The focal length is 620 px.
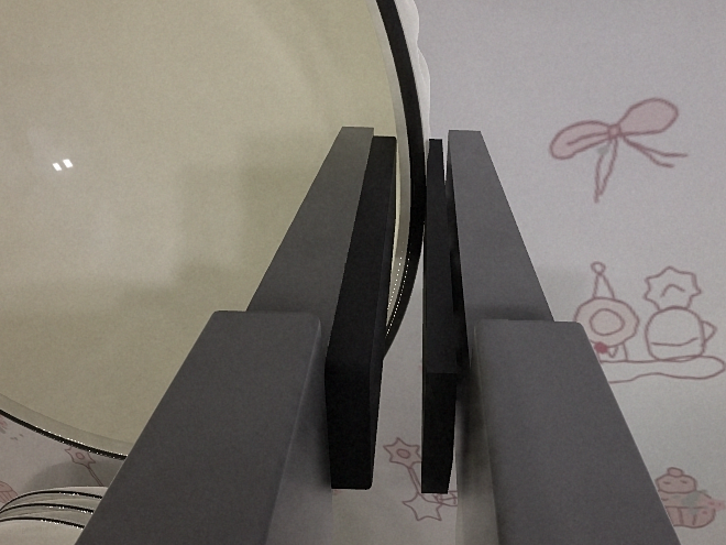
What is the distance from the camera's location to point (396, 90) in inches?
2.58

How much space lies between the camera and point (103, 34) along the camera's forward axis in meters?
0.136

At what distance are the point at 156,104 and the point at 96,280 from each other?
0.136ft

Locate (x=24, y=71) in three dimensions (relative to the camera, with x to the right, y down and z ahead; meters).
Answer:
(-0.071, -0.043, 0.138)

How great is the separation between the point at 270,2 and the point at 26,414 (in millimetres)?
91

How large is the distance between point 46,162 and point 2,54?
0.023 m

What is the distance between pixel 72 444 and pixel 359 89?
0.279 feet

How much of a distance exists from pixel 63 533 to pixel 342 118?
30.9 cm

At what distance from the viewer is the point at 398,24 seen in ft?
0.204

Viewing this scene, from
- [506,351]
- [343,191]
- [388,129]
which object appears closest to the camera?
[506,351]

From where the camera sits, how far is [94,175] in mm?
147

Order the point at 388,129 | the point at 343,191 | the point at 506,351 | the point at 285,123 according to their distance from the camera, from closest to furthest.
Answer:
1. the point at 506,351
2. the point at 343,191
3. the point at 388,129
4. the point at 285,123

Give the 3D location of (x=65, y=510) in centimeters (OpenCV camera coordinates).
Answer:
(-13.3, 10.7, 29.3)

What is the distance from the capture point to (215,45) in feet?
0.430

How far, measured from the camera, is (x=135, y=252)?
0.147 meters

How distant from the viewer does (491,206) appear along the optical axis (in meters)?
0.060

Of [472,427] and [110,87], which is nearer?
[472,427]

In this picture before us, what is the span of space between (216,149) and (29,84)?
41mm

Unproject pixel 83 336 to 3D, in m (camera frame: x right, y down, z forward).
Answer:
(-0.058, 0.013, 0.135)

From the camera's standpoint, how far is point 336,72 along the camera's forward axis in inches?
4.74

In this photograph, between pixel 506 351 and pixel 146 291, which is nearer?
pixel 506 351

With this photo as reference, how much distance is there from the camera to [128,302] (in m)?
0.142
